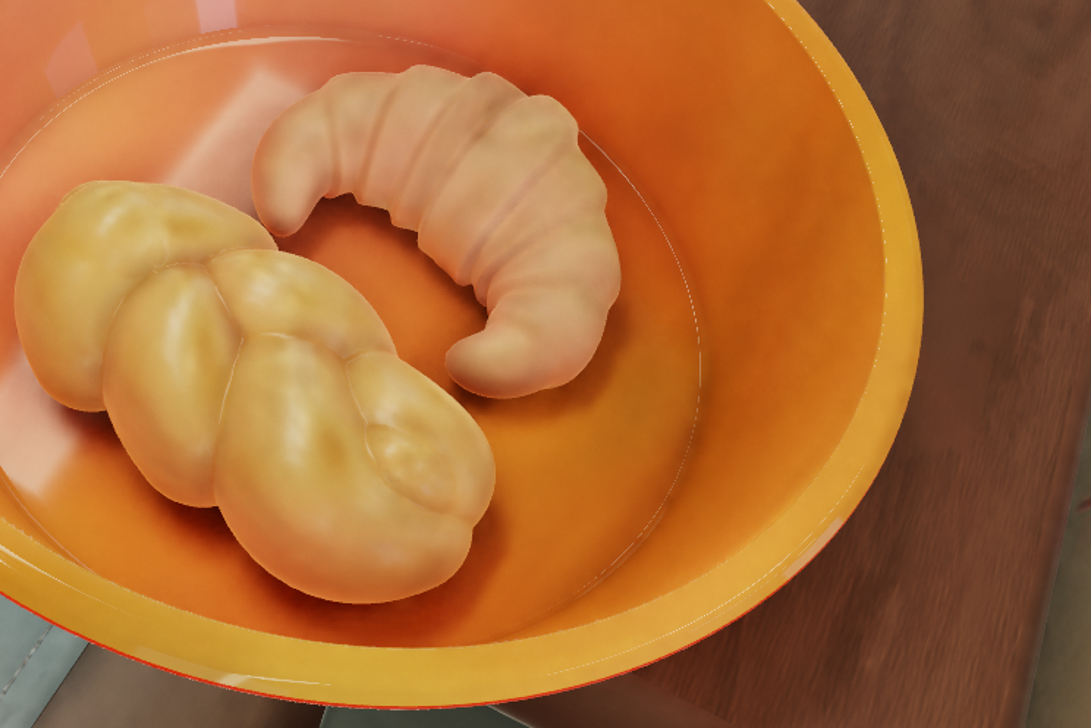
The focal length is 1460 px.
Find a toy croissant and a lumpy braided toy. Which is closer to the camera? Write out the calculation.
Toy croissant: pixel (471, 197), depth: about 23.0 cm
Lumpy braided toy: pixel (264, 411), depth: about 19.3 cm
Depths: 19.3 < 23.0
Answer: lumpy braided toy
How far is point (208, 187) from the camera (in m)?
0.243
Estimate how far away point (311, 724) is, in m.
0.905
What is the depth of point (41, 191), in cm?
23.5
